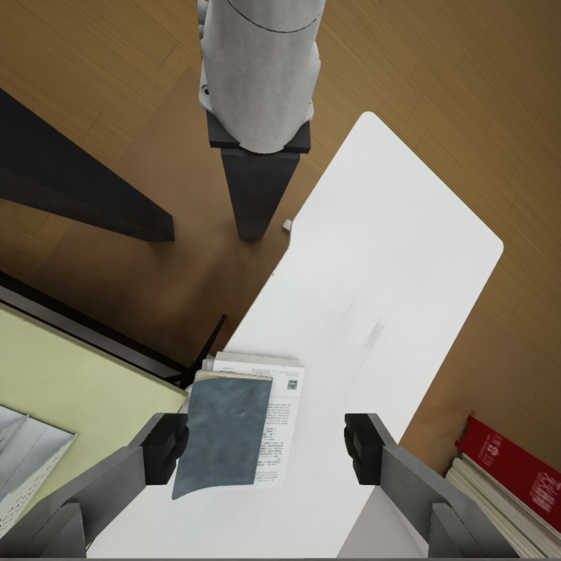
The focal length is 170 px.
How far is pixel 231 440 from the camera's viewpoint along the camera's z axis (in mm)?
328

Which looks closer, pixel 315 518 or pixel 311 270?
pixel 311 270

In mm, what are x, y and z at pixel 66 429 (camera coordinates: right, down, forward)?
(-398, 276, 320)

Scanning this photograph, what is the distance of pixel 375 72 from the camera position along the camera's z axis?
1.170 metres

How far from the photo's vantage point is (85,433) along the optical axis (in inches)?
12.84

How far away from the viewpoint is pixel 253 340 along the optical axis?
0.393 m

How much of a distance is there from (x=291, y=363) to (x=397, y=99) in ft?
6.086

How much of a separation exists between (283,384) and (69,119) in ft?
5.133

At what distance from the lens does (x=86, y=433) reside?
1.070ft

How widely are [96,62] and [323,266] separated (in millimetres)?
1561

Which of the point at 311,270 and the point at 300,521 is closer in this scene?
the point at 311,270

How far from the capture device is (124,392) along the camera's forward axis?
1.102 ft

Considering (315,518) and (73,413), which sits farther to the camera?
(315,518)

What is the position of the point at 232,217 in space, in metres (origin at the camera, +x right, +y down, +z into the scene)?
(-0.289, -0.381, 1.040)

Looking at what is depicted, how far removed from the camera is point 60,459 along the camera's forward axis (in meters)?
0.320

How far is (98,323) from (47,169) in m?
0.879

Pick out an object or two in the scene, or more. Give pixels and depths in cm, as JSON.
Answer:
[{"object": "dark blue gray book", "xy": [241, 421], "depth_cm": 33.0}]

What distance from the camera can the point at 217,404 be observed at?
12.57 inches
